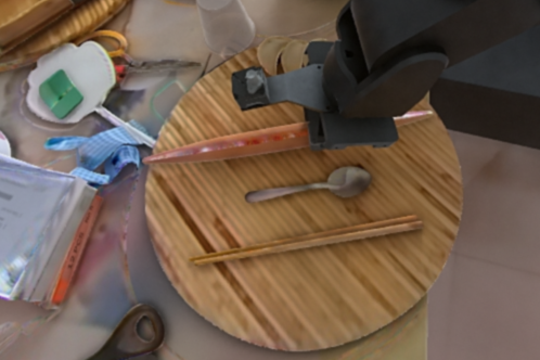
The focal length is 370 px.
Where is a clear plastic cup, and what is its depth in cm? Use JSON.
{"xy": [219, 29], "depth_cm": 46.5}
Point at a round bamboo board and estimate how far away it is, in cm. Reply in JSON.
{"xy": [351, 291], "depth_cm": 35.7}
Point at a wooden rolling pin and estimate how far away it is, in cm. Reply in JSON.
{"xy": [236, 143], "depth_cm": 39.2}
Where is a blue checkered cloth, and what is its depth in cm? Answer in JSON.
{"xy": [92, 150], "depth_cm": 43.6}
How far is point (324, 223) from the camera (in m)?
0.38
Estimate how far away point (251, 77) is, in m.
0.27
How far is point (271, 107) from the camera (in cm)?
44.0
